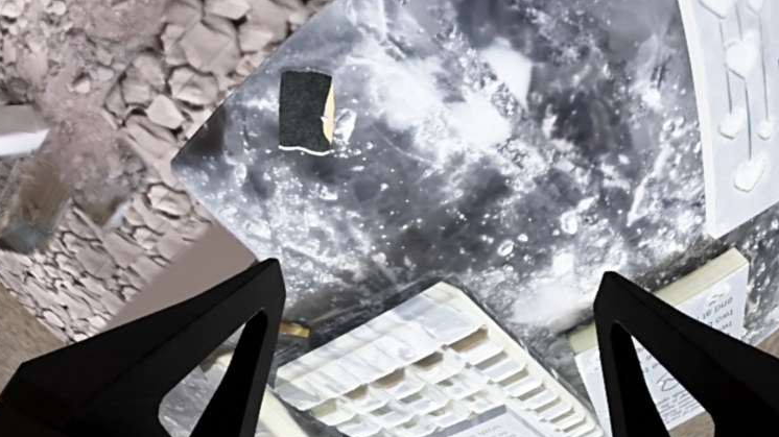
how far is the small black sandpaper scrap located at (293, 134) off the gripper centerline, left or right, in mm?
Left by 76 millimetres.
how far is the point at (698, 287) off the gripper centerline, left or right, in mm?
Right by 194 millimetres.
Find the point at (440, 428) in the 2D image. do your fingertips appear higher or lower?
Higher.
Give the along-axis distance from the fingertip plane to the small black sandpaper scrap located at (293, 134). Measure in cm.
10.5 centimetres.
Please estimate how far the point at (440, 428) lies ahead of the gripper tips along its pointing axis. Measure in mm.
95 millimetres.
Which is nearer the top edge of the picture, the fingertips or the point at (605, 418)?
The fingertips.
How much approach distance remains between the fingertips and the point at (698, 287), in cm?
12.3 centimetres.
